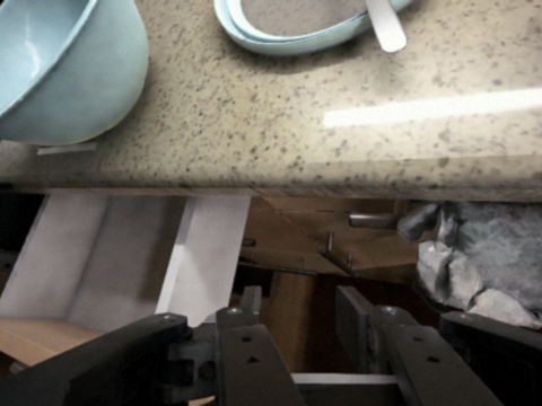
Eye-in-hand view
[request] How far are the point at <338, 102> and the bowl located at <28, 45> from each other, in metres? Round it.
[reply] 0.31 m
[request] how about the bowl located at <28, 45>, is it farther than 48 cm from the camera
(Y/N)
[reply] N
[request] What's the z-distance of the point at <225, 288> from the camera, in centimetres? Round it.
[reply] 31 cm
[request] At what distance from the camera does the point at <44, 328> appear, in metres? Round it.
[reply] 0.33 m
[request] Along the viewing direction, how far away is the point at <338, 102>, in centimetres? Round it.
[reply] 18 cm
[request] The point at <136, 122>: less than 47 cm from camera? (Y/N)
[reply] Y
